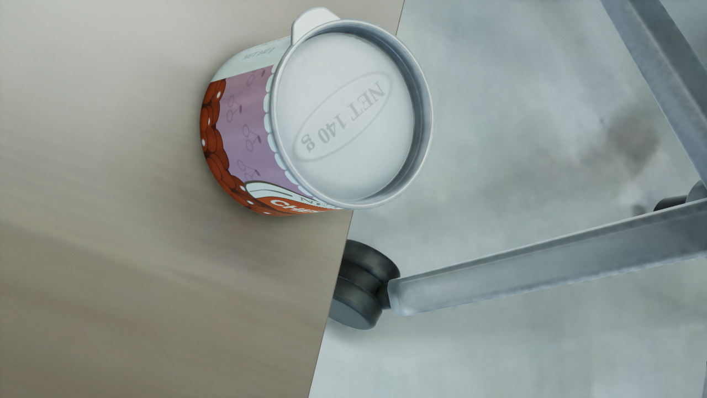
Judging from the image, how far is the grey office chair at (677, 224) from the spot at pixel (505, 387), in metres? Roughly is fine. Answer: 0.2 m
Judging from the image, how far is the spot at pixel (636, 205) from the spot at pixel (547, 173), in metres? Roughly is fine. Answer: 0.1 m
Judging from the image, how far is the spot at pixel (706, 169) from the spot at pixel (425, 154), in metres? Roughly is fine. Answer: 0.9 m
Judging from the image, how far is the spot at pixel (573, 73) from the spot at pixel (94, 303), in metres? Roughly is fine. Answer: 1.1 m
Looking at this photo, what's the depth of the grey office chair at (677, 224), in metres? Roughly is fine. Answer: 1.5 m
depth from camera for the spot at pixel (573, 73)
(Unit: metres) Roughly is fine. Answer: 1.6 m
Find the depth of the spot at pixel (547, 173). (Unit: metres) Roughly is fine. Answer: 1.6 m
